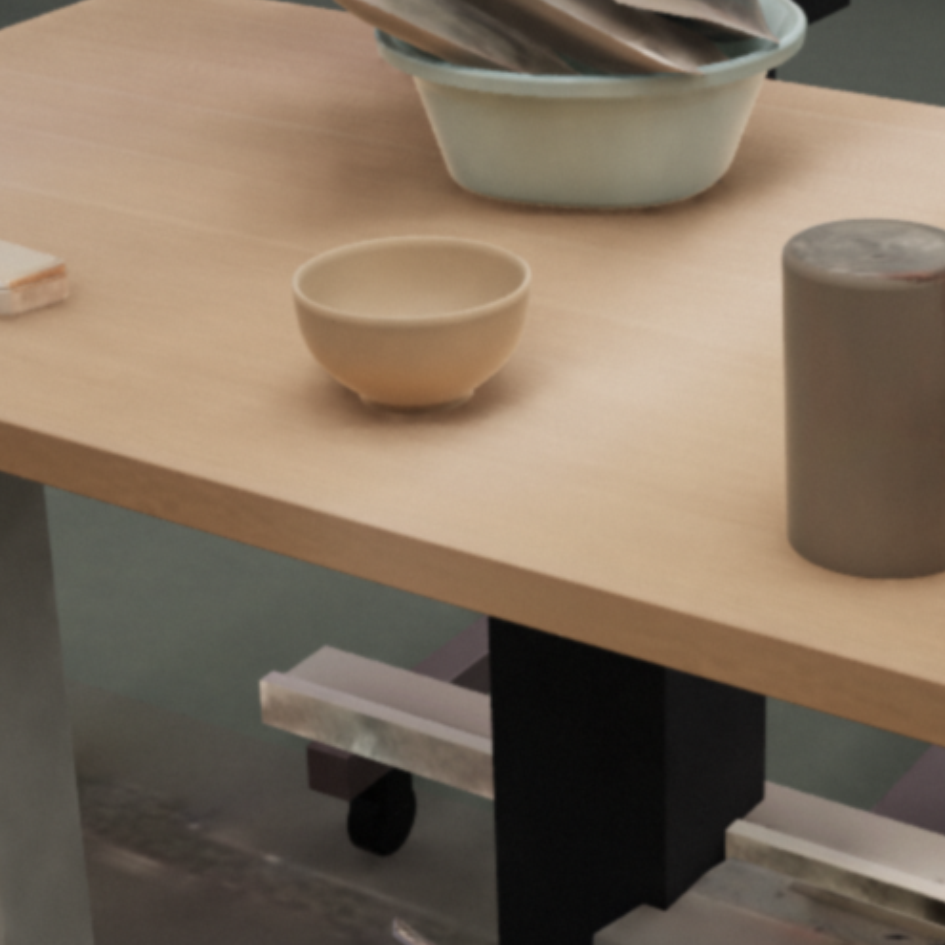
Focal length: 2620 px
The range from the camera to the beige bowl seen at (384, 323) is 41.3in.
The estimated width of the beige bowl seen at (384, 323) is 3.7in.
